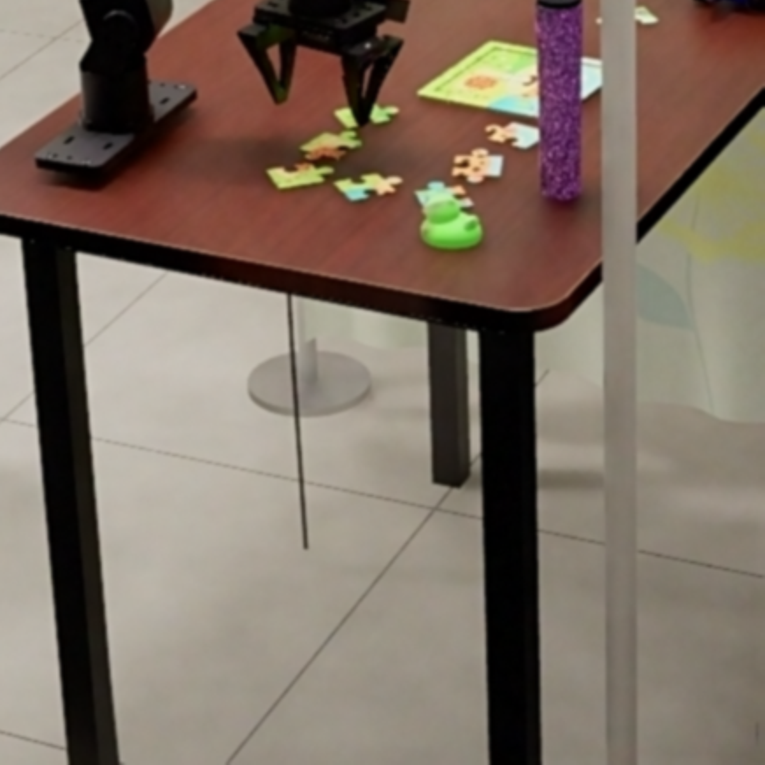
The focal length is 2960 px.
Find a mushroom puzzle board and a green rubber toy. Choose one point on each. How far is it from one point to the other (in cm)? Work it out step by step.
Mushroom puzzle board: pixel (506, 90), depth ≈ 275.8 cm
Green rubber toy: pixel (453, 232), depth ≈ 245.9 cm
Gap across the image ≈ 14.6 cm
Depth gap = 275.8 − 245.9 = 29.9 cm
Distance = √(gap across the image² + depth gap²) = √(14.6² + 29.9²) = 33.3 cm
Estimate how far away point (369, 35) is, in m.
2.584
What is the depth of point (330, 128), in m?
2.712
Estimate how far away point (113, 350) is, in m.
3.965
